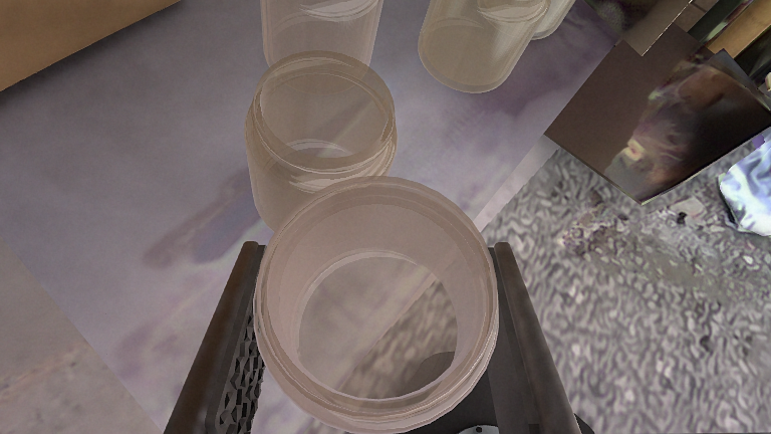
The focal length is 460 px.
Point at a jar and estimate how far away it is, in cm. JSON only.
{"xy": [372, 266], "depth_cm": 16.6}
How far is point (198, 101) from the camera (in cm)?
24.1
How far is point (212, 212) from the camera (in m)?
0.218
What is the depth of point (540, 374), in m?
0.094
